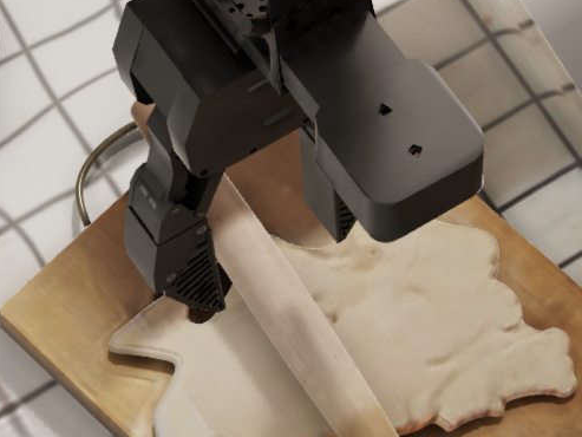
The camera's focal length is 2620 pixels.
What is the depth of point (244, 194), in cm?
121.9
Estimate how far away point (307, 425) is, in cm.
117.2
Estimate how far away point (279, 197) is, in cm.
121.8
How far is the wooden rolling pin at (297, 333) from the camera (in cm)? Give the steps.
Physical span: about 2.5 cm
Edge pixels: (276, 348), (323, 316)
Span in the image = sqrt((323 - 276)^2 + (348 - 316)^2) = 57 px
Distance = focal length * physical span / span in the image = 2620 * 2.5 / 57 = 114.9 cm
